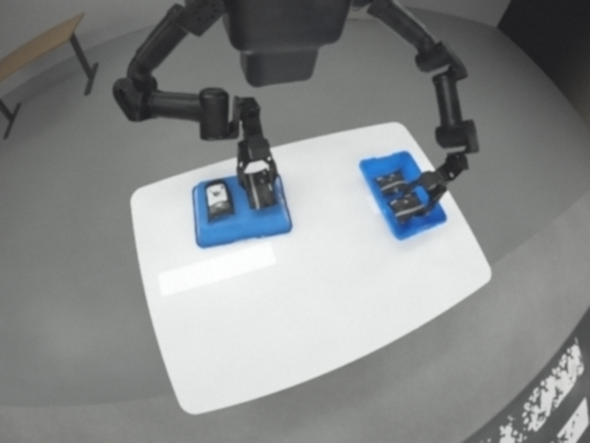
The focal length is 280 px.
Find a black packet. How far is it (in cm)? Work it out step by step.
Position in the image: (260, 188)
Edges: (246, 192), (271, 186)
Span in the image = sqrt((271 - 246)^2 + (192 - 186)^2) = 26 px
Actual span ≈ 7.8 cm
Distance from the camera = focal length * actual span / span in the image = 280 * 7.8 / 26 = 84.0 cm
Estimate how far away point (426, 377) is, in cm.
136.4
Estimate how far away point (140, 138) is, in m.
1.916
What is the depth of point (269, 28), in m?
0.562
